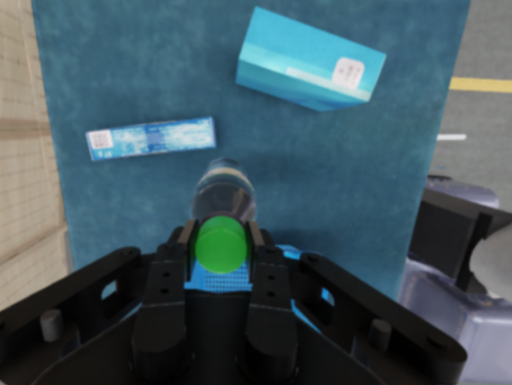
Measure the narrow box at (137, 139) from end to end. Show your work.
True size ≈ 21.6 cm
Endpoints: (89, 145), (215, 131)
Size in the image = √((215 − 89)² + (145 − 131)²) = 127 px
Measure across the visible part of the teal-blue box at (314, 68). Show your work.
True size ≈ 15.7 cm
Endpoints: (243, 43), (373, 90)
Size in the image = √((373 − 243)² + (90 − 43)²) = 138 px
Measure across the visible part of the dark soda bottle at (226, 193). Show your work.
True size ≈ 5.4 cm
Endpoints: (193, 191), (255, 195)
Size in the image = √((255 − 193)² + (195 − 191)²) = 62 px
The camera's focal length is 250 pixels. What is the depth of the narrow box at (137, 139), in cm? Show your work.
Depth = focal length × true size / size in the image = 250 × 21.6 / 127 = 42.5 cm
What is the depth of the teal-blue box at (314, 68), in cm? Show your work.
Depth = focal length × true size / size in the image = 250 × 15.7 / 138 = 28.4 cm
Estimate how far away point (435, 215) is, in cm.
58.5
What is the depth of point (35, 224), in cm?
104.4
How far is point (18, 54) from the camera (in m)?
0.793
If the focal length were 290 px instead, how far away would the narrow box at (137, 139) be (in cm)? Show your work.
Depth = focal length × true size / size in the image = 290 × 21.6 / 127 = 49.3 cm
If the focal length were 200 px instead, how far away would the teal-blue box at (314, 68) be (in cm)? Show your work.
Depth = focal length × true size / size in the image = 200 × 15.7 / 138 = 22.8 cm
